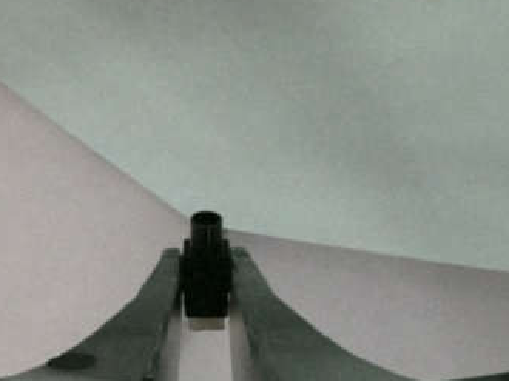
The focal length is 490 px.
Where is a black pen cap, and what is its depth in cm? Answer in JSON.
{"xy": [196, 253], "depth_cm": 13.8}
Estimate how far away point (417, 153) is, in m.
0.364
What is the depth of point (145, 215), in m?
0.803
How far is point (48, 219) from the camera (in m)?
0.676
